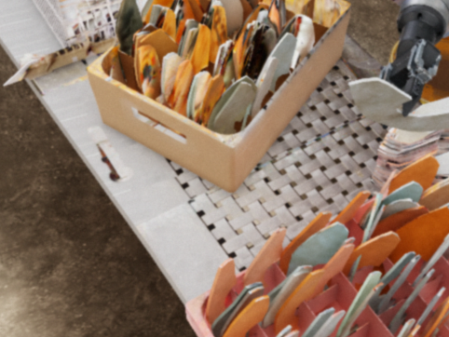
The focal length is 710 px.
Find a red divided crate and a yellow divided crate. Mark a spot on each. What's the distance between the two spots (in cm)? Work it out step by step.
Red divided crate: at (297, 308), depth ≈ 101.8 cm
Yellow divided crate: at (249, 58), depth ≈ 122.3 cm
Offset in the image plane ≈ 41.0 cm
Depth offset = 122.3 - 101.8 = 20.5 cm
Total distance = sqrt(offset in the image plane^2 + depth offset^2) = sqrt(41.0^2 + 20.5^2) = 45.8 cm
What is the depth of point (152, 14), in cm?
121.4
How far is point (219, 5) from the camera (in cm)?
124.6
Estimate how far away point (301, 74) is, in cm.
127.9
